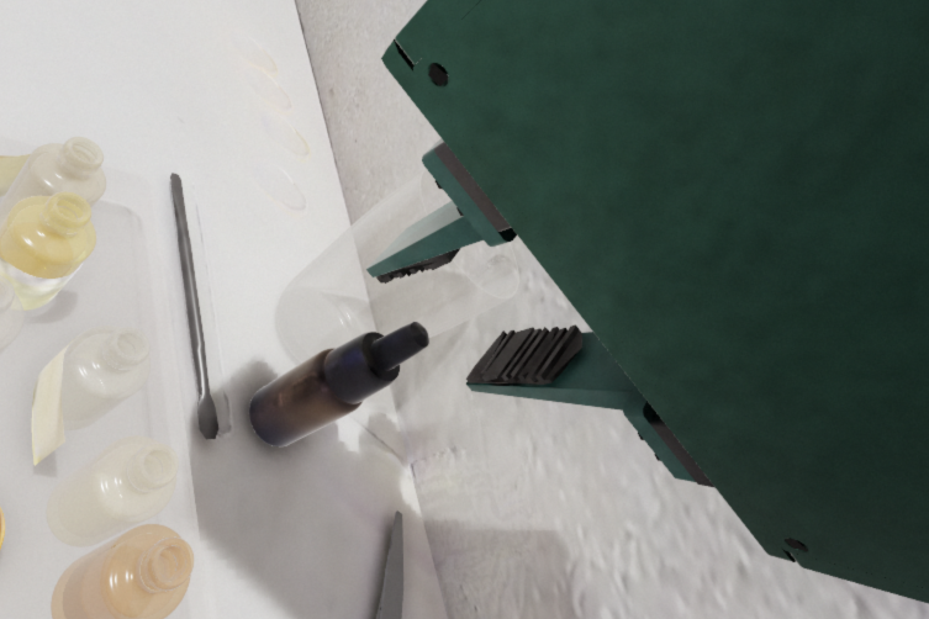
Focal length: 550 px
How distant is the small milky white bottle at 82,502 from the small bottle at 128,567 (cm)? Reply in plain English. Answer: The direct distance between the small bottle at 128,567 and the small milky white bottle at 82,502 works out to 2.4 centimetres.
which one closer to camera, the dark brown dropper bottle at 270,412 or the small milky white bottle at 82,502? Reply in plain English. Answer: Between the dark brown dropper bottle at 270,412 and the small milky white bottle at 82,502, the one more in the foreground is the small milky white bottle.
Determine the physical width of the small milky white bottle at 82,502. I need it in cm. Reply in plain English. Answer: The small milky white bottle at 82,502 is approximately 2.3 centimetres in width.
